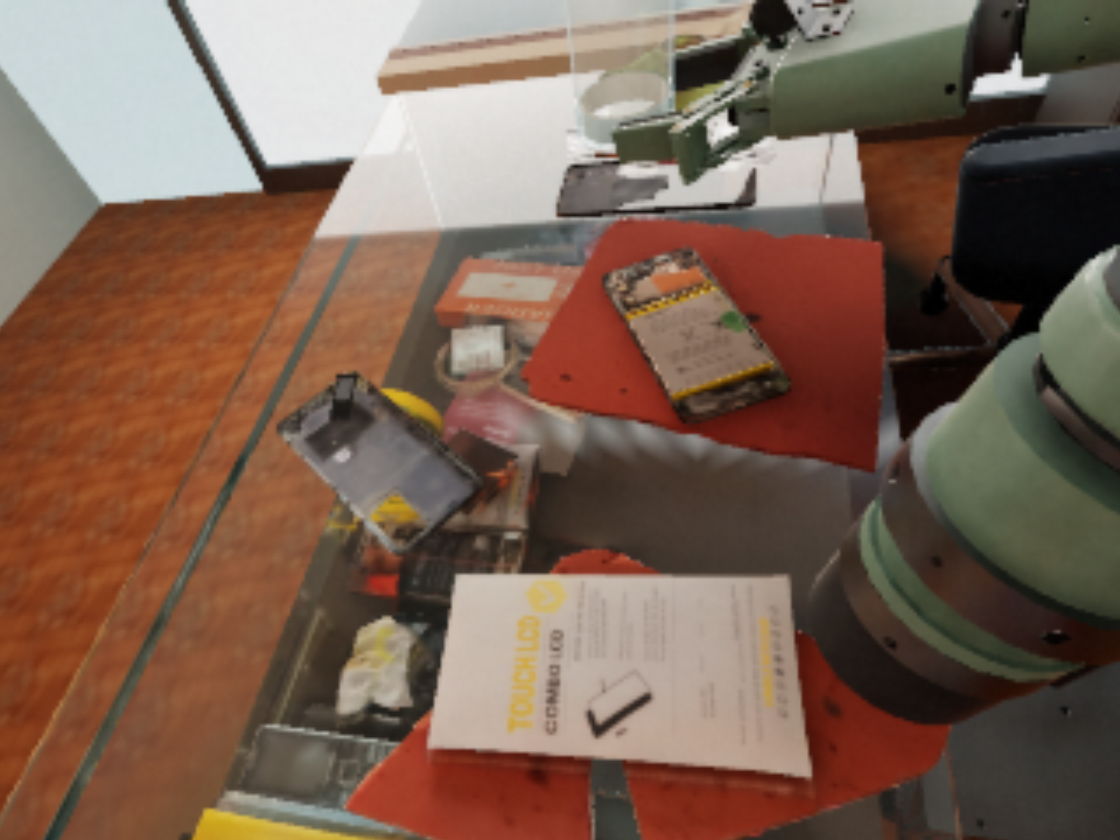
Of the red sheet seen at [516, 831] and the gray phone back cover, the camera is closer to the red sheet.
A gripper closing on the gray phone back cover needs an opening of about 8cm.
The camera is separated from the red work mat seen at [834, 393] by 42cm.
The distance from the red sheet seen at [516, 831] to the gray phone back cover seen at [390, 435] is 27cm.
